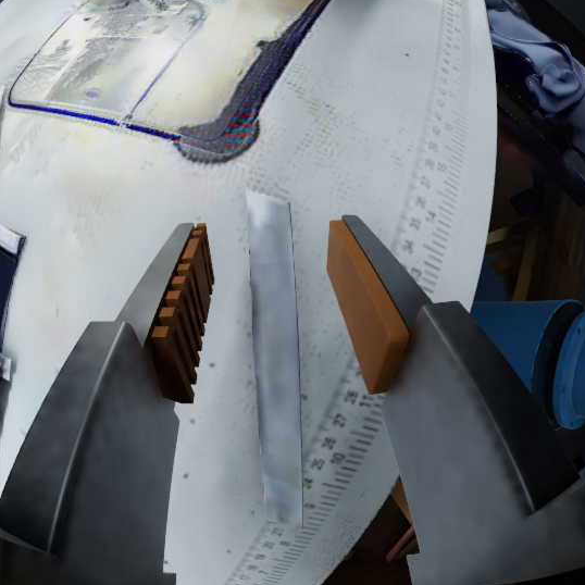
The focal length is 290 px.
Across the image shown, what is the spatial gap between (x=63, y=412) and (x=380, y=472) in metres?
0.117

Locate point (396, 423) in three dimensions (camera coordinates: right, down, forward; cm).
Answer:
(1.6, 2.0, 4.1)

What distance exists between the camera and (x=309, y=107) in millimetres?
105

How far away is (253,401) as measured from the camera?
9.9cm

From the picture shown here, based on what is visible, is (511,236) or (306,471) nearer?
(306,471)

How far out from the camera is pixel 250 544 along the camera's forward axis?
0.096 metres

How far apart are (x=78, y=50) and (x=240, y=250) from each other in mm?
165

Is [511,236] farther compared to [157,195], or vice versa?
[511,236]

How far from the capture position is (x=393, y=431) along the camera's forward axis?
42mm

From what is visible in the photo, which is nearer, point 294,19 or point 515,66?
point 294,19

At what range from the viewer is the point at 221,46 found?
103 millimetres

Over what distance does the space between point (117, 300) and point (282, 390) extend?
2.69 inches

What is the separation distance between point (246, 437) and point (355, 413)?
0.133ft

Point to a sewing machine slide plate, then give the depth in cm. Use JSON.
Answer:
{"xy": [124, 76], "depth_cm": 9.8}

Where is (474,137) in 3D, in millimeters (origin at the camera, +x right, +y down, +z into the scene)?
(91, -74, 111)

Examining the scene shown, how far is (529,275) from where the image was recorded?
0.478m

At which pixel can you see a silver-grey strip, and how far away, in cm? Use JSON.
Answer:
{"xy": [277, 375], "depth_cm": 9.7}

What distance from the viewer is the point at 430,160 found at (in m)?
0.108

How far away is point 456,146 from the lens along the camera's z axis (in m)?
0.110
